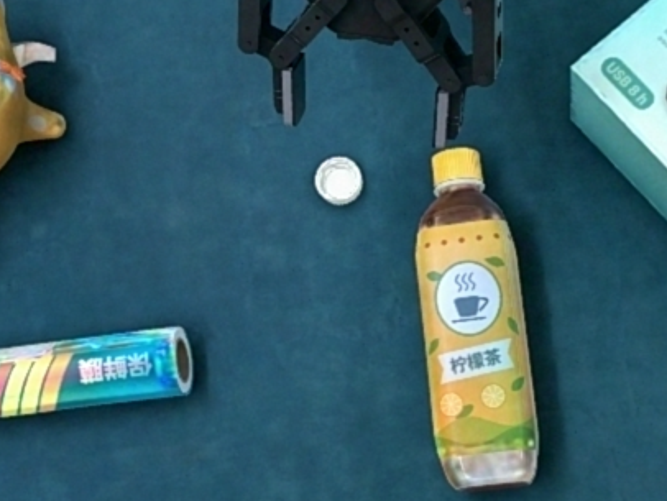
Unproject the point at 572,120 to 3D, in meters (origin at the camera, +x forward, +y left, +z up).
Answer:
(0.874, -0.155, 0.084)

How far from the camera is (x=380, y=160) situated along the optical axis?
89.4cm

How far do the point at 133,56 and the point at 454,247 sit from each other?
0.286m

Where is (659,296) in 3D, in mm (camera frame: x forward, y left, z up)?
(838, -204, -29)

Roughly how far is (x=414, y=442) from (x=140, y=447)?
0.593ft

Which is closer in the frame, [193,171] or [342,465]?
[342,465]

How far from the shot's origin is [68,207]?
929 millimetres

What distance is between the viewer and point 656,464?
814 millimetres

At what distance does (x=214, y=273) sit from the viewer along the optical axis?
89.7 cm

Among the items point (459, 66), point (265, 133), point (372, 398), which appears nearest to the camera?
point (459, 66)

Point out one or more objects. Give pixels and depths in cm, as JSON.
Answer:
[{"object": "yellow drink bottle", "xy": [487, 335], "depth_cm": 79.2}, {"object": "white bottle cap", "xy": [342, 184], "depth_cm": 89.3}]

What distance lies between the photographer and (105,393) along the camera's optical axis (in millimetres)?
854

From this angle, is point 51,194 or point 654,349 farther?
point 51,194

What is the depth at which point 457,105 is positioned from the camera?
0.738 metres

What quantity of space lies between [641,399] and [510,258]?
4.82 inches

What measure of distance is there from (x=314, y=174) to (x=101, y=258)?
0.156 metres

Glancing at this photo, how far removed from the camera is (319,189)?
2.904ft

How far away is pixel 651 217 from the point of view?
85.1 centimetres
